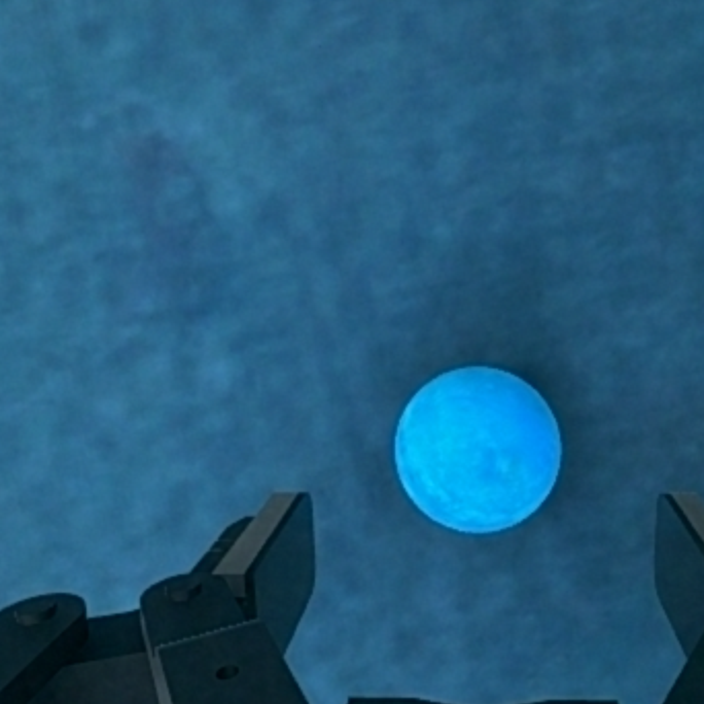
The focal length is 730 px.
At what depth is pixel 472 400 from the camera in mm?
202

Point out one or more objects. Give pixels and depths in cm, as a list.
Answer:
- blue ball (453,431): 19.9 cm

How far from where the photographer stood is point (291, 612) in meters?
0.14

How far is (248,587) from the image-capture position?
116 millimetres

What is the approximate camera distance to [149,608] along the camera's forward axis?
0.11 meters

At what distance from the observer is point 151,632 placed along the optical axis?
99mm

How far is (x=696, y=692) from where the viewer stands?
0.228 ft

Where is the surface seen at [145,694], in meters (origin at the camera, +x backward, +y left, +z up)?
(-0.105, 0.028, -0.047)

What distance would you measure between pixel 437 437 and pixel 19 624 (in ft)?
0.39

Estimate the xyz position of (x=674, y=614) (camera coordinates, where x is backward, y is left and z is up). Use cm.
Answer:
(-12.7, -5.9, -4.8)

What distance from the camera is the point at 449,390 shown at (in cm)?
20.7

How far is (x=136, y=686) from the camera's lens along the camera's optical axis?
4.13 inches
